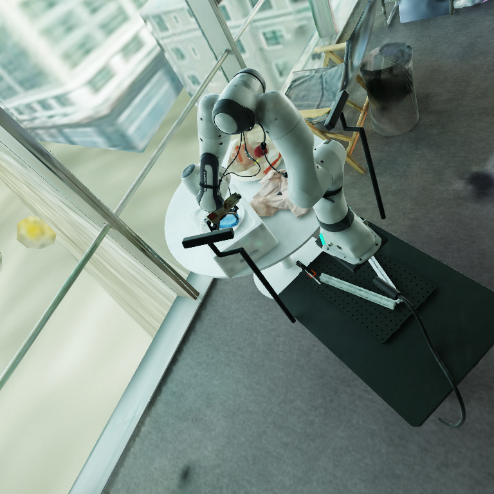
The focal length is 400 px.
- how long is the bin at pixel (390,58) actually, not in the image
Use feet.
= 2.0
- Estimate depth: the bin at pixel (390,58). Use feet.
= 8.5
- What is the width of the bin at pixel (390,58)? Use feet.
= 1.1
